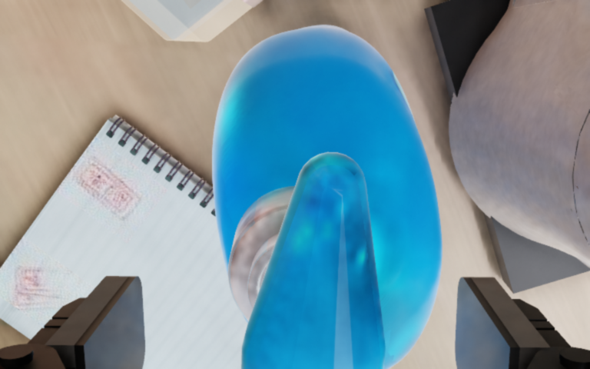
Question: Depth reading at the spot at pixel (526, 69) (cm)? Answer in a sentence.
Answer: Relative to the camera, the spot at pixel (526, 69) sits at a depth of 30.3 centimetres.

Question: Depth of the spot at pixel (85, 307) from the viewer (cm)? Answer in a sentence.
Answer: In camera coordinates, the spot at pixel (85, 307) has a depth of 12.6 centimetres.

Question: Is it the case that the spot at pixel (503, 32) is closer to the camera than the spot at pixel (218, 220)?
Answer: No.

Question: The spot at pixel (503, 32) is how far from the spot at pixel (526, 69) (cm)? Answer in a sentence.
Answer: distance from the spot at pixel (526, 69) to the spot at pixel (503, 32) is roughly 4.9 centimetres

Question: please estimate depth for the spot at pixel (481, 274)
I need it in cm. Answer in a sentence.
Answer: Relative to the camera, the spot at pixel (481, 274) sits at a depth of 41.2 centimetres.

Question: quick q: the spot at pixel (319, 198) under 6 centimetres from the cam?
Answer: No.

Question: How far does the spot at pixel (428, 236) lie from the point of view of this shot (cm)? Answer in a sentence.
Answer: The picture puts the spot at pixel (428, 236) at a depth of 19.2 centimetres.

